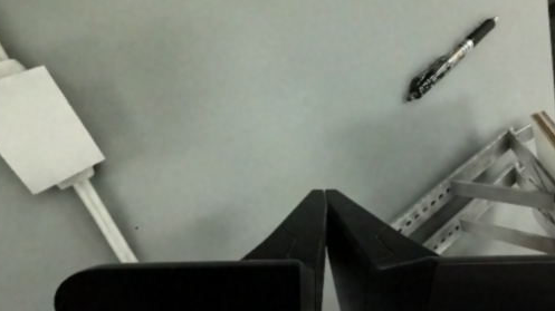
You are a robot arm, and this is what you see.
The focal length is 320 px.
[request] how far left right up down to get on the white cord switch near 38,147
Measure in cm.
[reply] Left by 11.6 centimetres; up by 1.2 centimetres.
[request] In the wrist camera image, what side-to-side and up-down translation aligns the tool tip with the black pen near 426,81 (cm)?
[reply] Right by 9.7 centimetres; up by 1.9 centimetres.
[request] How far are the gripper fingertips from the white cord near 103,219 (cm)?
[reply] 11.8 centimetres.
